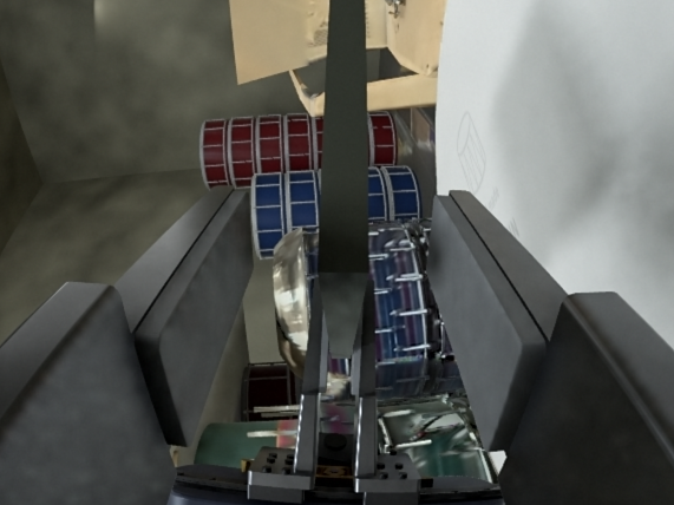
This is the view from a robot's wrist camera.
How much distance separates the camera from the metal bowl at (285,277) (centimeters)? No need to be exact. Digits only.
99
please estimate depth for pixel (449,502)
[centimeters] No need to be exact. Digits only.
16
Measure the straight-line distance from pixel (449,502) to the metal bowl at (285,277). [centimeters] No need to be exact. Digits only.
84
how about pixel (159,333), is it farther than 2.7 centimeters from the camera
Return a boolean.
true
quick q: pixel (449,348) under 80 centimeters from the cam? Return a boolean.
false
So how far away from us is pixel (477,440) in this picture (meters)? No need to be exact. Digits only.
0.63
